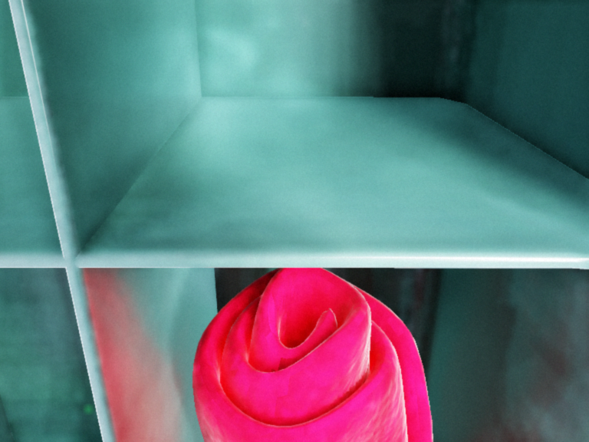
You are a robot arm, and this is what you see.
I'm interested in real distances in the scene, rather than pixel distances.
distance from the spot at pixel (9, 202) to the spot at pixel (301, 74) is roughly 0.06 m
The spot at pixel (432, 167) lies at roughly 0.07 m from the camera.
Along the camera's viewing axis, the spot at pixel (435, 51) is 0.10 m out.
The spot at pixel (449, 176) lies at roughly 0.07 m from the camera.
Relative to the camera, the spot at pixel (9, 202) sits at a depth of 0.06 m.
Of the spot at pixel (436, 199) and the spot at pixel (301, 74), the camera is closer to the spot at pixel (436, 199).
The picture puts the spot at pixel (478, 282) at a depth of 0.10 m.
